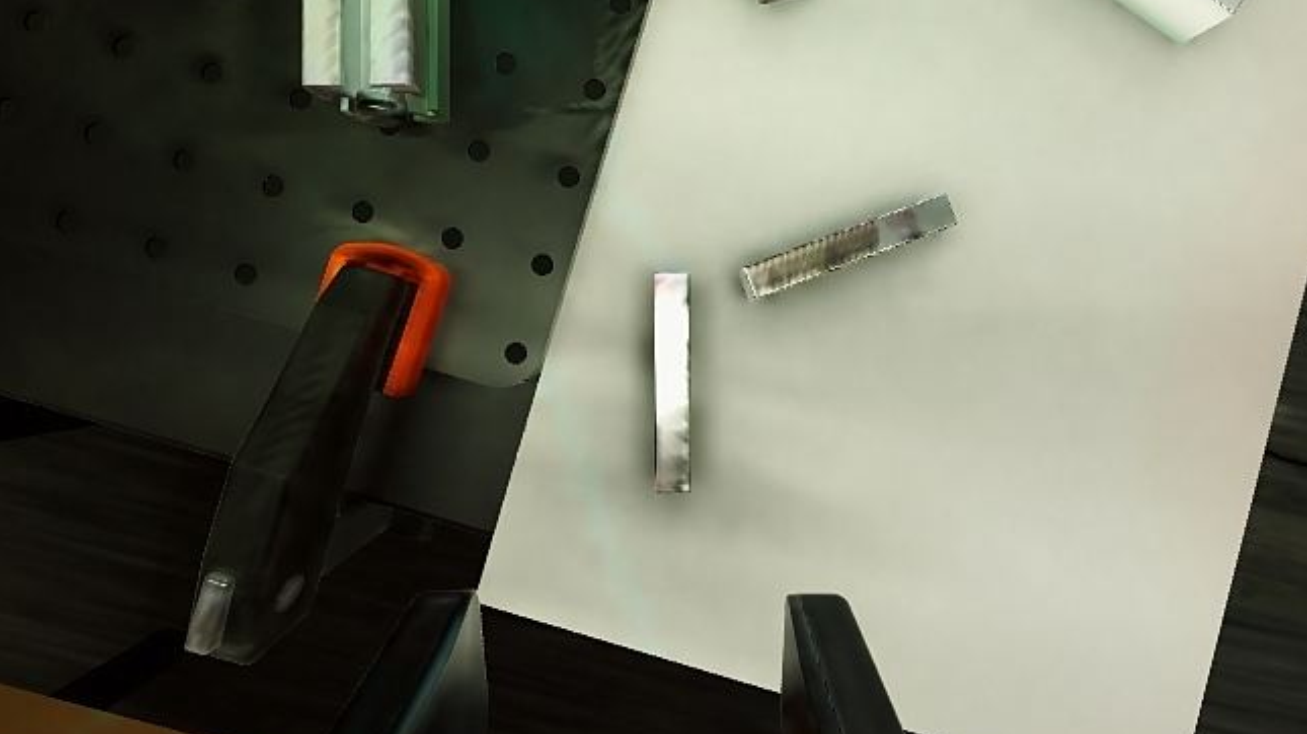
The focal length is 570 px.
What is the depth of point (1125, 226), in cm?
16.0
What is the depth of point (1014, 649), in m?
0.156
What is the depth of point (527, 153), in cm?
15.6
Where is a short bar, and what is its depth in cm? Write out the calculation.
Location: (669, 430)
Edges: (672, 272), (672, 492)
Size in the image = 492 - 272 = 220 px
Physical size ≈ 5.7 cm
Depth = focal length · physical size / size in the image = 570 · 5.7 / 220 = 14.8 cm
